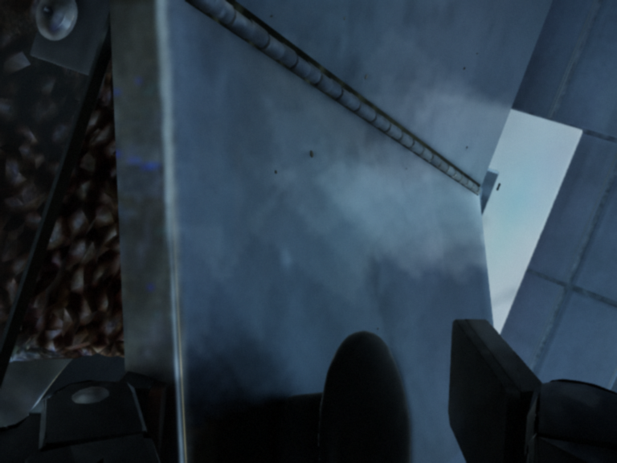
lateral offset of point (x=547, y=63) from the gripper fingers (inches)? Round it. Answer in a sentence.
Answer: In the left-right direction, point (x=547, y=63) is displaced from the claw by 6 inches to the right.
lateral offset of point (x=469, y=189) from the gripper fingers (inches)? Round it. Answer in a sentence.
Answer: In the left-right direction, point (x=469, y=189) is displaced from the claw by 3 inches to the right.
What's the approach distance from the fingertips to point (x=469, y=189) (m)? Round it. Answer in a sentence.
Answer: Depth-wise, along the approach, point (x=469, y=189) lies in front of the fingers by 0.19 metres.
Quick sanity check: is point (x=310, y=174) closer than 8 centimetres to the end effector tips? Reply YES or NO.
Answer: YES.
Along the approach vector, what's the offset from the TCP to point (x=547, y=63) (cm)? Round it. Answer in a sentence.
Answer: For the fingertips to be even with point (x=547, y=63), the arm must advance 33 centimetres.
